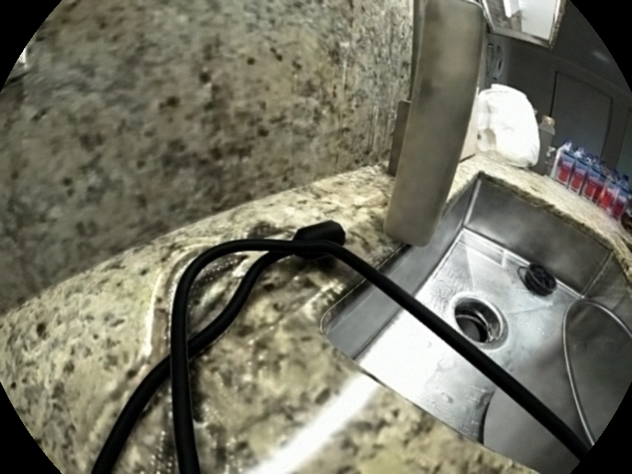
How much farther away does the white plastic bag at (516,145) sit than the spot at (409,269)? (Unit: cm)
Answer: Roughly 29.1 cm
From the camera's point of view, which is nearer: the black power cord at (330,241) or the black sink stopper at (542,276)?
Answer: The black power cord
For this image, determine the depth of the spot at (511,142). (Unit: cm)
Answer: Roughly 52.3 cm
the spot at (304,190) or the spot at (429,123) nearer to camera
Answer: The spot at (429,123)
I need to know if the spot at (370,201) is closer than 50 cm to the camera.
Answer: Yes
